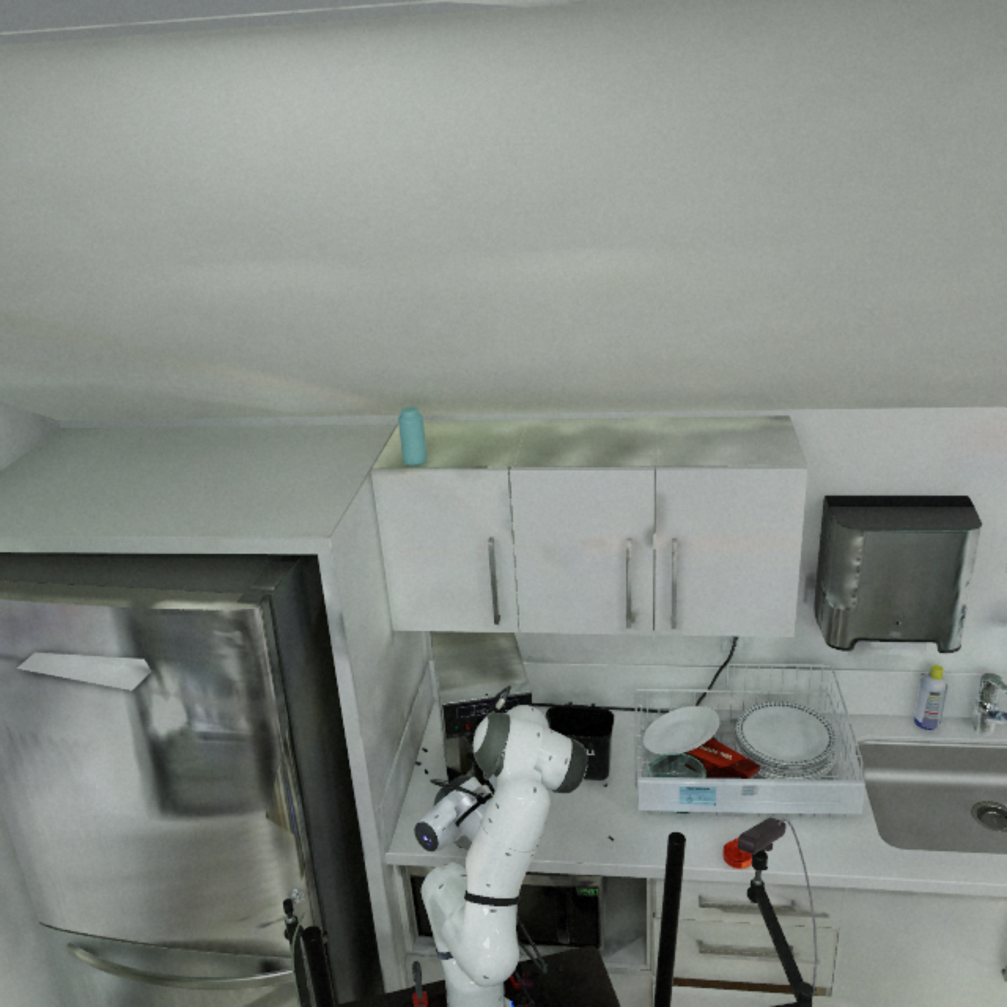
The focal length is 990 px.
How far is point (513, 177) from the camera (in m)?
1.163
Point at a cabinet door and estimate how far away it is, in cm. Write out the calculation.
Pixel: (471, 510)
Edge pixels: (382, 554), (514, 546)
Apparent span = √((514 - 382)² + (554 - 546)²) = 132 px
True span ≈ 33.5 cm
Distance from the camera = focal length × true span / apparent span = 990 × 33.5 / 132 = 251.2 cm
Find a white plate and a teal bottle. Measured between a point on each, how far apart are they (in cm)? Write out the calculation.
White plate: at (798, 726), depth ≈ 275.1 cm
Teal bottle: at (414, 417), depth ≈ 233.4 cm
Gap across the image ≈ 132.2 cm
Depth gap = 275.1 - 233.4 = 41.7 cm
Straight-line distance = √(gap across the image² + depth gap²) = √(132.2² + 41.7²) = 138.6 cm
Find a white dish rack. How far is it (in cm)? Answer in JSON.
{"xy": [667, 787], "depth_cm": 249.1}
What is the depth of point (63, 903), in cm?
243.7
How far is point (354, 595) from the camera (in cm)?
225.4
